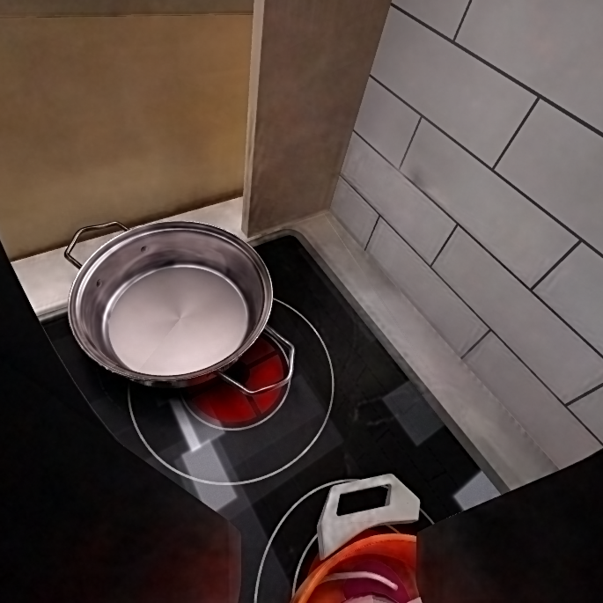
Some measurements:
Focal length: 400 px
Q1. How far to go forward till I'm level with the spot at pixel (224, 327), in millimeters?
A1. 140 mm

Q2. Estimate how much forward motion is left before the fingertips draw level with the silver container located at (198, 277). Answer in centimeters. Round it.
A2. 16 cm

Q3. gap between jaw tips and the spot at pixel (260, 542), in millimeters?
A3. 99 mm

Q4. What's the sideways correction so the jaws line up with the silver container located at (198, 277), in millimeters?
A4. 68 mm to the left

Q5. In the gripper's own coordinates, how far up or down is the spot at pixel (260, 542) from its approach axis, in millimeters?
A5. 57 mm down

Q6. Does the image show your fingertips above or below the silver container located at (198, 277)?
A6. Below

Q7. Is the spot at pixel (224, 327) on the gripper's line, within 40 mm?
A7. No

